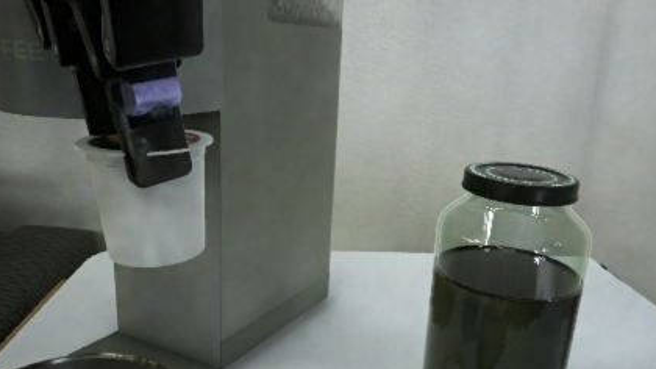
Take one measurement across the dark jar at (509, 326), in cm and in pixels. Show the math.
Real span ≈ 8.6 cm
Endpoints: (428, 318), (574, 334)
Apparent span = √((574 − 428)² + (334 − 318)²) = 147 px
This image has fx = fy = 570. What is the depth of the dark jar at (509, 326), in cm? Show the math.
Depth = focal length × real span ÷ apparent span = 570 × 8.6 ÷ 147 = 33.3 cm
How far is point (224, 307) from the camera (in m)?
0.41
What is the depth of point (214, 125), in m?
0.37
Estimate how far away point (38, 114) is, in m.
0.30
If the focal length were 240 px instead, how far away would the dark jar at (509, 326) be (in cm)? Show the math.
Depth = focal length × real span ÷ apparent span = 240 × 8.6 ÷ 147 = 14.0 cm
